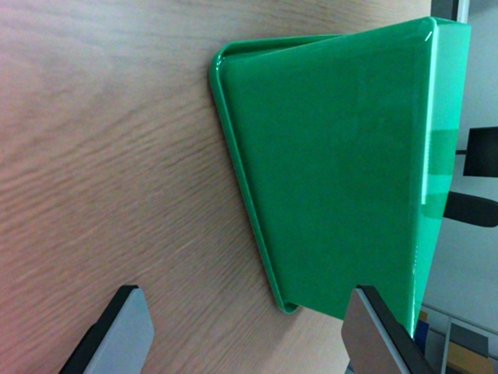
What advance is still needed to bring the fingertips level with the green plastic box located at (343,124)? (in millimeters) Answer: 63mm.
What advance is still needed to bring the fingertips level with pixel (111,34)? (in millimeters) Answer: 73mm.
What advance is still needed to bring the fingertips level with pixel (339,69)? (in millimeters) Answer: 64mm.
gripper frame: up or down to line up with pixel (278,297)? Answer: Down.
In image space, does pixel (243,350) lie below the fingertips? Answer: Yes.
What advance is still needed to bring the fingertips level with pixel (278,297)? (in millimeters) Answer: 98mm.
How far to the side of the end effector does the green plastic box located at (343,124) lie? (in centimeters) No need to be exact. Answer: Right by 6cm.
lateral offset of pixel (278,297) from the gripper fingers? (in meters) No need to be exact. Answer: Right by 0.03m.
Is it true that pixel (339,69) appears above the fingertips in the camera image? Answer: Yes.
